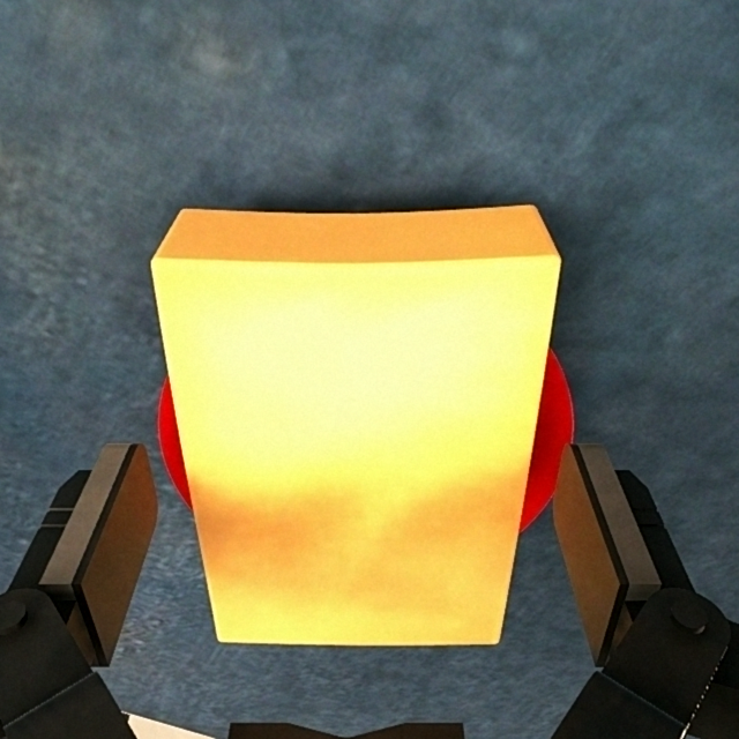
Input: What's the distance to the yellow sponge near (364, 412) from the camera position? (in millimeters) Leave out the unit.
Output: 134
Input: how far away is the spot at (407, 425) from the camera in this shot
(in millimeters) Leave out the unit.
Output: 136
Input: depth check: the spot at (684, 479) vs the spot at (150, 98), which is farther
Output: spot at (684, 479)
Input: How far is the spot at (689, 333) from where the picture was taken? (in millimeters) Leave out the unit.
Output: 173
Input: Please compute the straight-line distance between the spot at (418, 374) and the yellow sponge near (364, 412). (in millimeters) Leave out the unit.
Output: 13
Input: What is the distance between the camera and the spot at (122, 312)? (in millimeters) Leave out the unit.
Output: 170
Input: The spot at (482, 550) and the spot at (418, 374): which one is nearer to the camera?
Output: spot at (418, 374)
